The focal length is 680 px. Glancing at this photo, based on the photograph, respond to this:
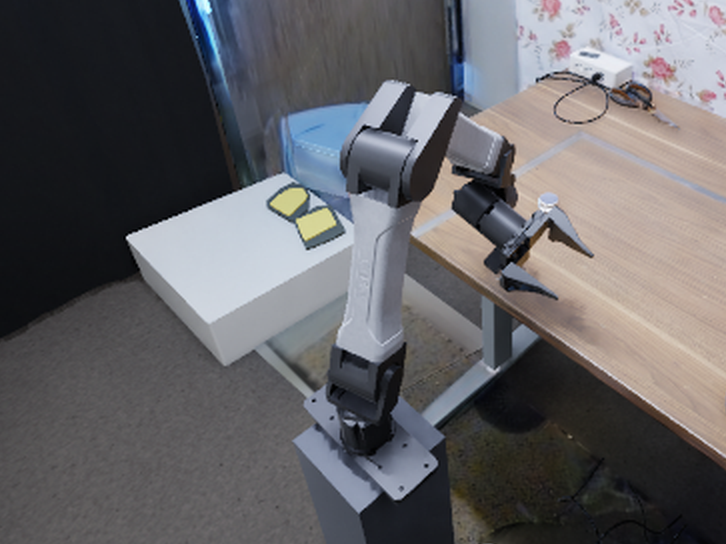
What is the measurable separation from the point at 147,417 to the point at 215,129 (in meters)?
0.949

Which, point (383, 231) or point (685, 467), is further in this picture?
point (685, 467)

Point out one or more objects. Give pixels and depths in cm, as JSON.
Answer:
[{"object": "white power box", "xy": [613, 77], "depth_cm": 146.4}, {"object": "large white box", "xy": [295, 271], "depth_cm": 220.1}]

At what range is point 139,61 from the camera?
216.8 cm

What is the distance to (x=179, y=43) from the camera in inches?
86.94

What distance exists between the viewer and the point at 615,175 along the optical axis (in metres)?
1.258

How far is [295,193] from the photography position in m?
2.467

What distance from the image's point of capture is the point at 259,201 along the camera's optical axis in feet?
8.162

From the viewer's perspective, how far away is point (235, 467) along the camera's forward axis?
1.967 meters

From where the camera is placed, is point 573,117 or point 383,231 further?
point 573,117

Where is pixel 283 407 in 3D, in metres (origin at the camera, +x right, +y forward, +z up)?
(-0.205, 2.079, -0.370)

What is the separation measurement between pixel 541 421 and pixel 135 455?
1093mm

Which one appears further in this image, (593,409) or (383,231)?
(593,409)

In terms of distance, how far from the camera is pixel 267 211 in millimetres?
2440

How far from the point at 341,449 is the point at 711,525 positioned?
1.173 meters

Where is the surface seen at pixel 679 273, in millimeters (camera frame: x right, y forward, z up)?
(518, 1052, -3)

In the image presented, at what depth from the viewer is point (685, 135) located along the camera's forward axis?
1324mm

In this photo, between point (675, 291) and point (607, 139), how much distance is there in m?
0.448
